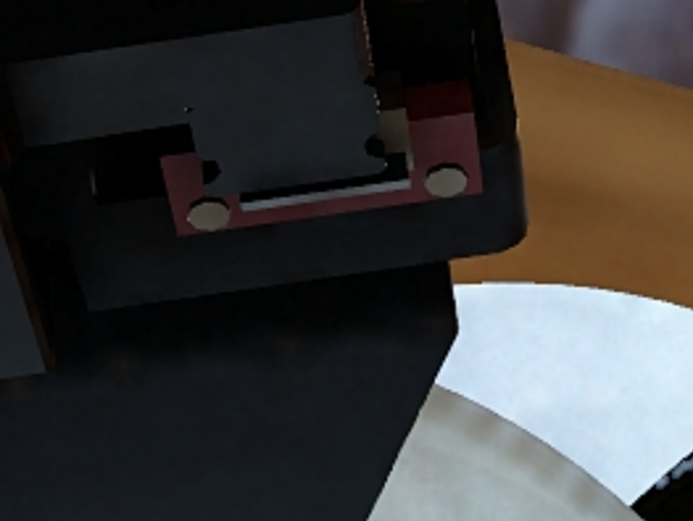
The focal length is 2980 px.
1. Would the spot at pixel 617,190 be more than 0.5 m from the camera in this shot?
No.
2. What depth does the camera see the spot at pixel 130,209 at (metres)?
Around 0.15 m.
3. What's the 3D distance the spot at pixel 275,422 to the spot at pixel 681,509 (metres)?
Around 0.05 m.
4. Give the depth of the spot at pixel 538,124 relative to the camera. I need it in metres.
Around 0.37 m.
5. What distance is the spot at pixel 275,422 from the camera at (metres)?
Around 0.19 m.
